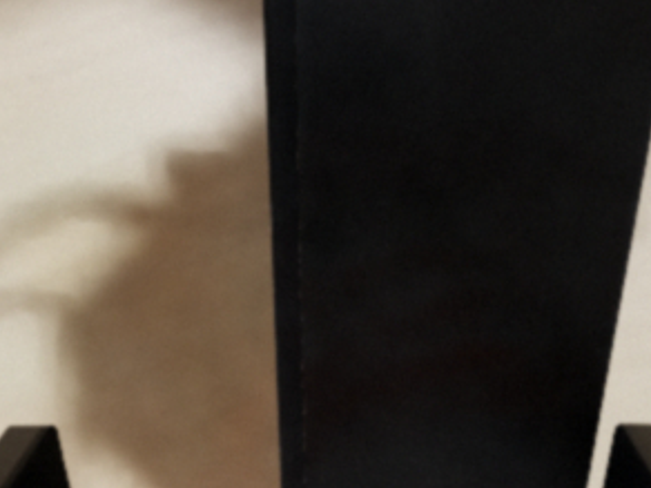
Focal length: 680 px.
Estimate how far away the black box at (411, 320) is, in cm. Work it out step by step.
True size ≈ 5.1 cm
Opposite edges: (274, 320), (617, 320)
Size in the image = 617 − 274 = 343 px
Distance = focal length × true size / size in the image = 680 × 5.1 / 343 = 10.1 cm
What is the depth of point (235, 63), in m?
0.224
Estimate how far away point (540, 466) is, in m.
0.110
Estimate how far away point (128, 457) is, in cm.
29.0
